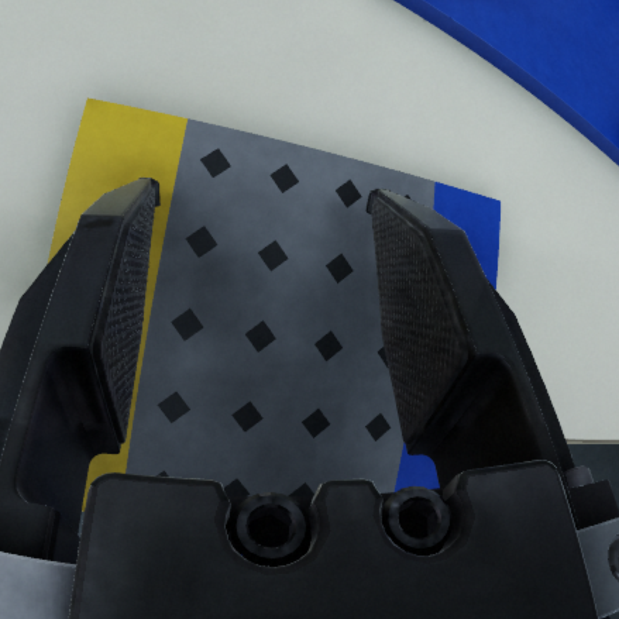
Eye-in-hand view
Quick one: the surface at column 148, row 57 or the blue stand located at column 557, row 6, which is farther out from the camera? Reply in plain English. It would be the blue stand located at column 557, row 6.
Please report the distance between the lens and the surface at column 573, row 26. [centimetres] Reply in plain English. Around 16.6 cm.
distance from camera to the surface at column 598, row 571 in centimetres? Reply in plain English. About 3.8 cm.
